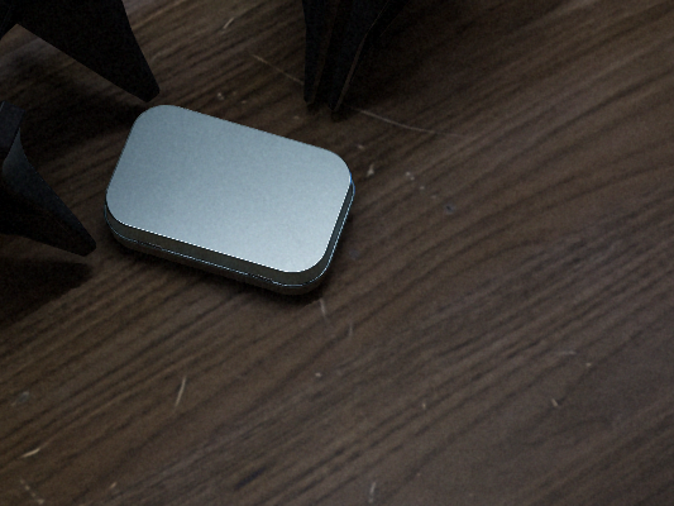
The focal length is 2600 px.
<question>Calculate the distance from point (261, 426) to point (431, 329). (in inches) Round it.</question>
<answer>3 inches</answer>
<question>Calculate the distance from the small tin can seen at (267, 200) to point (243, 445). (in inches) Round it.</question>
<answer>4 inches</answer>
<question>Calculate the distance from point (559, 268) to point (109, 181). (in inches) Round it.</question>
<answer>7 inches</answer>
<question>Calculate the distance from point (424, 294) to point (491, 10). (in inches) Round it.</question>
<answer>6 inches</answer>
<question>From the camera, how far is the small tin can seen at (267, 200) in inches? Round it.</question>
<answer>42 inches</answer>
<question>If I'm looking through this camera, how far away is point (559, 268) in inches? Round it.</question>
<answer>42 inches</answer>
